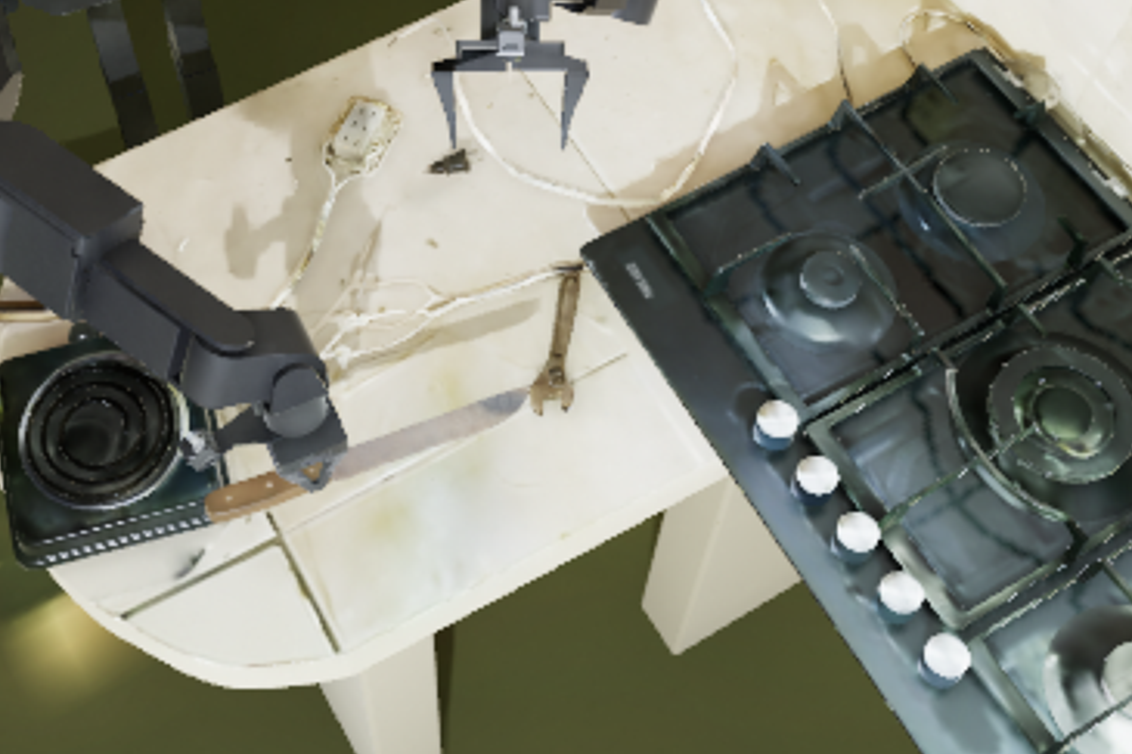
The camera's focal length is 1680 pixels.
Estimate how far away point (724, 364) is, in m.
1.688
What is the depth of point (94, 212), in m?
1.432
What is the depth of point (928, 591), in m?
1.542
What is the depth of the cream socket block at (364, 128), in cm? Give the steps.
Actual span: about 9.1 cm
Endpoints: (341, 169), (381, 101)
Span in pixels = sqrt((381 - 341)^2 + (169 - 101)^2) = 79 px
Depth = focal length * actual span / span in pixels = 1680 * 9.1 / 79 = 193.5 cm
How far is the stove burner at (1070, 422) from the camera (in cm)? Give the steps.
Actual span: about 13.8 cm
Endpoints: (1008, 360), (1116, 468)
Span in pixels = sqrt((1116 - 1008)^2 + (468 - 360)^2) = 153 px
Depth = focal length * actual span / span in pixels = 1680 * 13.8 / 153 = 151.5 cm
